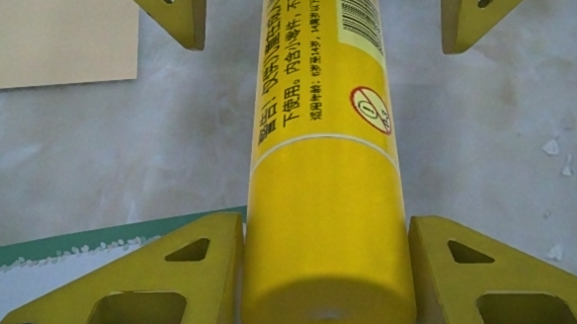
**Question:** How far is the yellow glue stick near <329, 51> displaced sideways from the gripper fingers? Use m.
**Answer:** right by 0.001 m

**Question:** Quick check: fingertips to the yellow glue stick near <329, 51>, along the approach axis, how far? Use m.
**Answer:** 0.028 m

